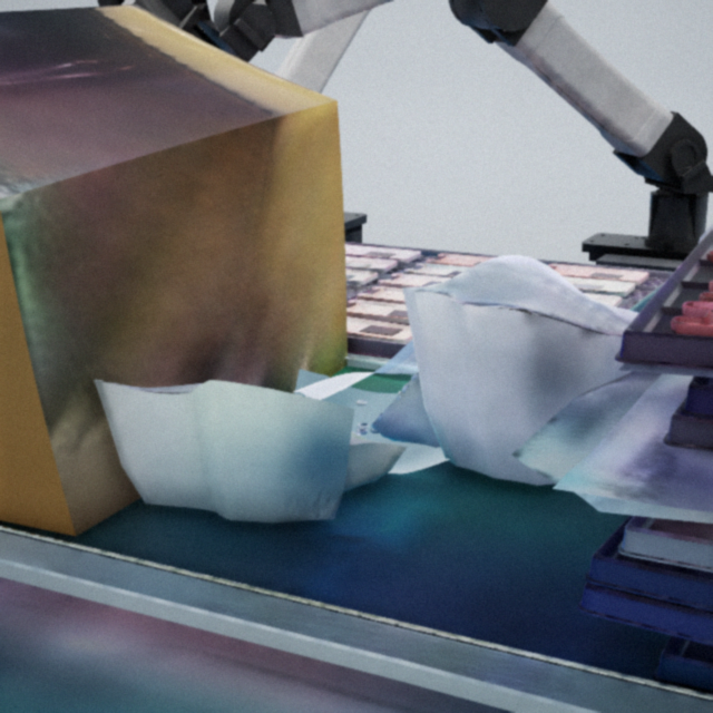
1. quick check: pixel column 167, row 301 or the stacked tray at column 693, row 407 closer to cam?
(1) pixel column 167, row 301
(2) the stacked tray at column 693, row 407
2
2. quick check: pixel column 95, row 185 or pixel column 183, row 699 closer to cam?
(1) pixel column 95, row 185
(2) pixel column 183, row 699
2
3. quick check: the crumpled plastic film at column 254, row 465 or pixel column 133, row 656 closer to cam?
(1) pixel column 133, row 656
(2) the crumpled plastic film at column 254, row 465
1
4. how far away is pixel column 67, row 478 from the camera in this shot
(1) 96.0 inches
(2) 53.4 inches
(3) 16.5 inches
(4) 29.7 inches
4
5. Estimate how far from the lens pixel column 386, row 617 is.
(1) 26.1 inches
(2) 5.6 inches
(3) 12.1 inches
1
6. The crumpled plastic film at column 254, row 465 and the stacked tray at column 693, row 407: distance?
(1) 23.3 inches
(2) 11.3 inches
2
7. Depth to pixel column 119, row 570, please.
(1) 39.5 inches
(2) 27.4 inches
2
